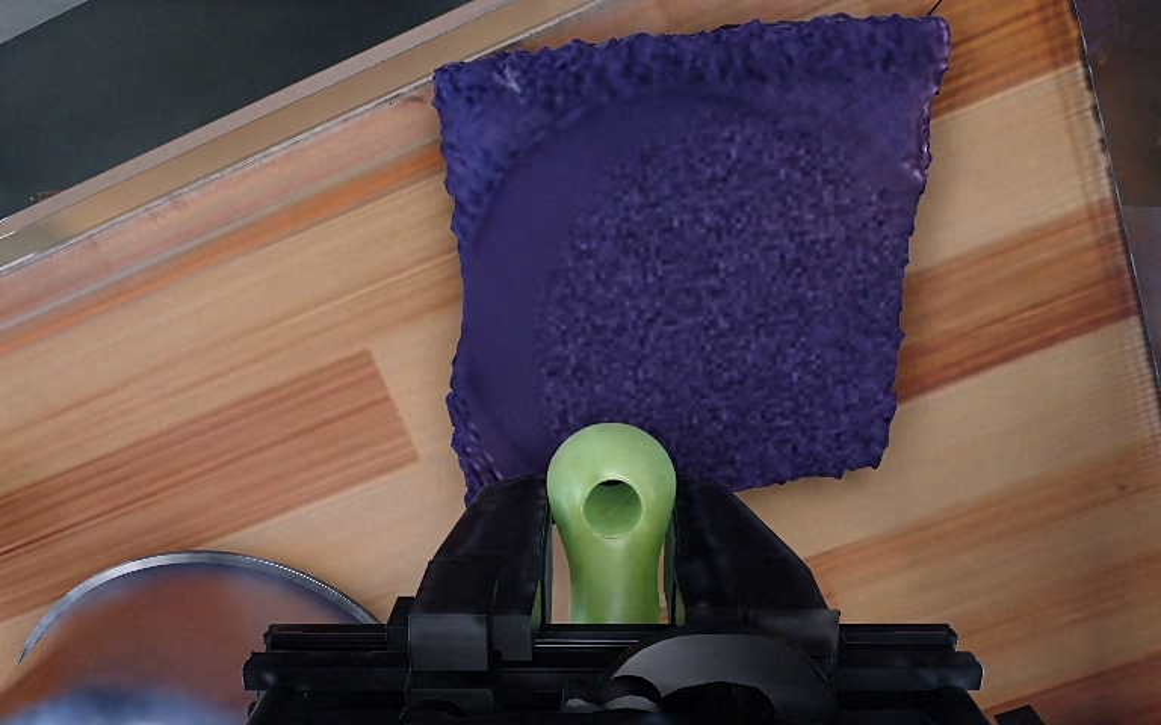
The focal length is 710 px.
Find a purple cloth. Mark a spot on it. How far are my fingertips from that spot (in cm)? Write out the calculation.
Where the fingertips would meet: at (608, 524), depth ~ 14.3 cm
Purple cloth: at (606, 204), depth ~ 14.5 cm
Forward = object depth - fingertip depth = 14.5 - 14.3 = 0.2 cm
Right of the fingertips ~ 0.0 cm
Down from the fingertips ~ -6.5 cm
Total distance = sqrt(forward**2 + right**2 + down**2) = sqrt(0.2**2 + 0.0**2 + (-6.5)**2) = 6.5 cm
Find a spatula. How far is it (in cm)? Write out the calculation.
Location: (617, 565)
Opposite edges: (555, 523), (668, 523)
Size in pixels = 668 - 555 = 113 px
Physical size ~ 2.0 cm
Distance = focal length * physical size / size in pixels = 710 * 2.0 / 113 = 12.6 cm
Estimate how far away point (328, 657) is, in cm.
9.8
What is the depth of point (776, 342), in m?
0.15
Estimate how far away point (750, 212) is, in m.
0.15
